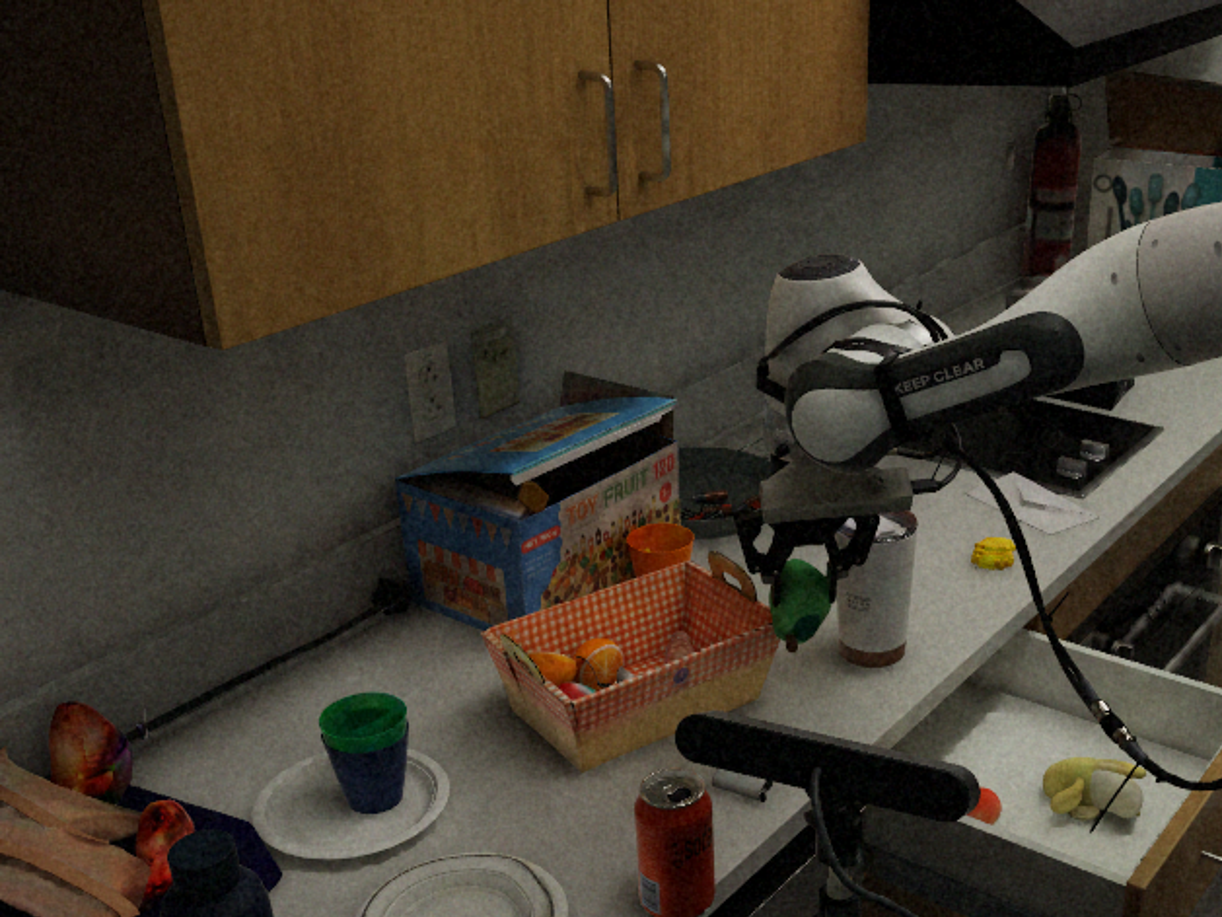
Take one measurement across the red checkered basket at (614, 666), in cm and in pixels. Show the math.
Physical size: about 28.4 cm
Edge pixels: (512, 710), (764, 604)
Size in pixels = sqrt((764 - 512)^2 + (710 - 604)^2) = 273 px
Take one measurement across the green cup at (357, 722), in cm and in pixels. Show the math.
Physical size: about 7.8 cm
Edge pixels: (321, 728), (406, 716)
Size in pixels = sqrt((406 - 321)^2 + (728 - 716)^2) = 86 px
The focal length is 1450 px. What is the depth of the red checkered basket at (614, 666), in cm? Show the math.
Distance = focal length * physical size / size in pixels = 1450 * 28.4 / 273 = 150.8 cm
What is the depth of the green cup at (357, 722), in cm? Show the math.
Distance = focal length * physical size / size in pixels = 1450 * 7.8 / 86 = 131.5 cm
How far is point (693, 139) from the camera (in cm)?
144.4
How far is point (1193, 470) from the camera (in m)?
2.216
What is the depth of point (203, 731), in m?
1.506
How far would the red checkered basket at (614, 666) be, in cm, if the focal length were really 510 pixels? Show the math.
Distance = focal length * physical size / size in pixels = 510 * 28.4 / 273 = 53.1 cm
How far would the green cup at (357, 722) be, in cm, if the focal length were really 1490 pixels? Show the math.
Distance = focal length * physical size / size in pixels = 1490 * 7.8 / 86 = 135.1 cm
